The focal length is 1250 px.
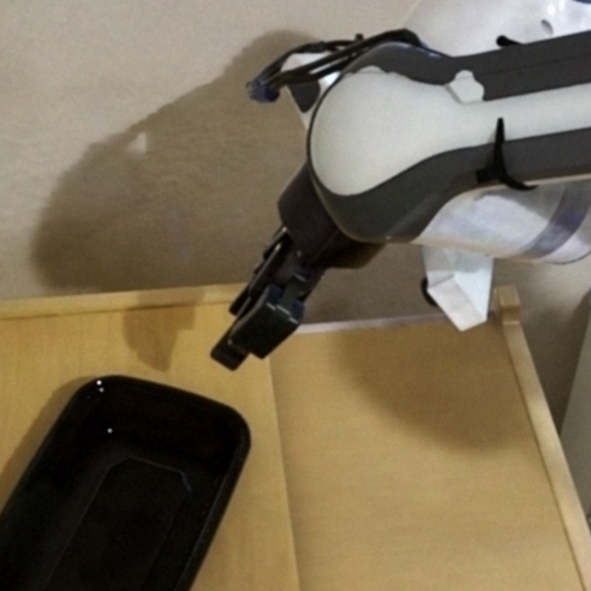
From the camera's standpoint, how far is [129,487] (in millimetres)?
933

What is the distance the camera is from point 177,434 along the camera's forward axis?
37.84 inches

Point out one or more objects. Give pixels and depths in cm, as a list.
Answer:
- black tray (105, 541): 90.2 cm

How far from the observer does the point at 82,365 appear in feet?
3.327

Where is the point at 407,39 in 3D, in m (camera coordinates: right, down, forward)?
(0.056, -0.129, 0.622)

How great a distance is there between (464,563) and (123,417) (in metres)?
0.277

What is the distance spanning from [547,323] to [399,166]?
742 millimetres

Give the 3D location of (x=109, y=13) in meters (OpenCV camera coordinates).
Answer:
(-0.146, -0.221, 0.961)

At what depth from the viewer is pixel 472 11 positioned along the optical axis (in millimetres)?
673

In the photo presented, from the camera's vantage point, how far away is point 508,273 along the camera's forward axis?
1.230 m

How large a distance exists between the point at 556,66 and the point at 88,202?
64.3 centimetres

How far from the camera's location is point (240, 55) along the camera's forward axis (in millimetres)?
1004

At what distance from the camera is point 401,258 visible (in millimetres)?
1199

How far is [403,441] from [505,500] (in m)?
0.091

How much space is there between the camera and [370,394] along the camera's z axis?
1.045 metres
